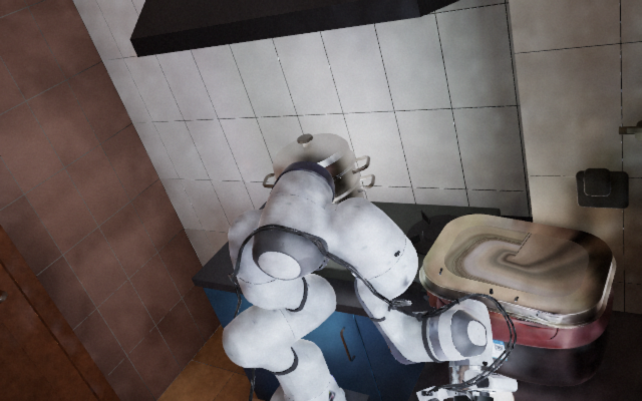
The rounded rectangular container at column 522, row 256 is at a depth of 1.2 metres.
Between the spot at column 108, row 266 and the rounded rectangular container at column 522, row 256, the distance is 1.8 metres.
Between the spot at column 341, row 272 and the spot at column 15, row 229, the distance is 1.3 metres.
The scene depth at the spot at column 447, row 273 is 1.2 metres.
Seen from the camera, the spot at column 63, row 213 lies at a depth of 2.2 metres.
From the lens, the spot at column 341, row 272 is about 1.7 metres away.
Comparing how far the spot at column 9, row 183 and the spot at column 108, row 266 are from the camera, the nearer is the spot at column 9, row 183.
The spot at column 616, row 178 appears at a camera distance of 1.2 metres.
